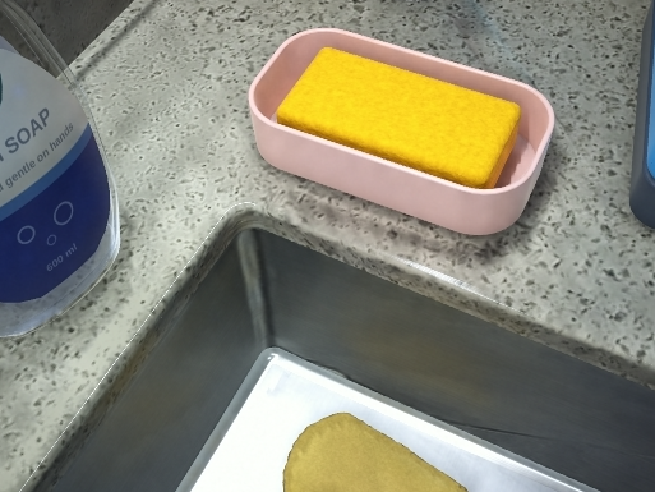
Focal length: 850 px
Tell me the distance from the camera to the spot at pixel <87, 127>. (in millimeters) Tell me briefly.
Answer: 338mm.
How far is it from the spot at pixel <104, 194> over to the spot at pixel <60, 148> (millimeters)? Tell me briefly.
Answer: Just about 43mm.
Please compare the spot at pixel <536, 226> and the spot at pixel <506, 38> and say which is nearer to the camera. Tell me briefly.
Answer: Closer: the spot at pixel <536, 226>
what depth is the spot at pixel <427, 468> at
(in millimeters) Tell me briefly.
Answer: Close to 480mm.
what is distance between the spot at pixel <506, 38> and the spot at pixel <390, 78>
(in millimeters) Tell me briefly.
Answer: Approximately 103mm.
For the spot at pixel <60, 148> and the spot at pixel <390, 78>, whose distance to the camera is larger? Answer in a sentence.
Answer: The spot at pixel <390, 78> lies farther out.
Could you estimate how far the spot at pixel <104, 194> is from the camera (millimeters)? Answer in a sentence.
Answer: That's 363mm.
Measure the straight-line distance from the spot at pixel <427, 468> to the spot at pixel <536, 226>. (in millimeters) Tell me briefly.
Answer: Somewhere around 159mm.
